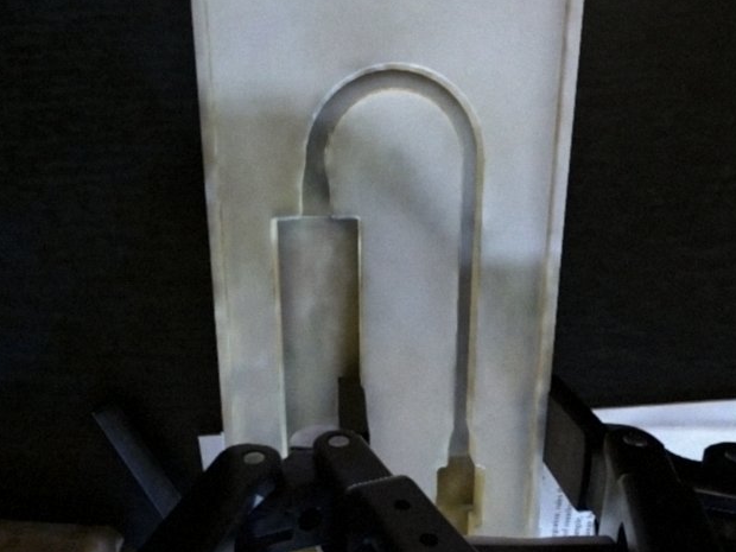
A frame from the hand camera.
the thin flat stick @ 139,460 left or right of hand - left
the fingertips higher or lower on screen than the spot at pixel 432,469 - higher
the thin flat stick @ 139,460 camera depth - 0.19m
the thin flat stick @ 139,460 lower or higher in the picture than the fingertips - lower
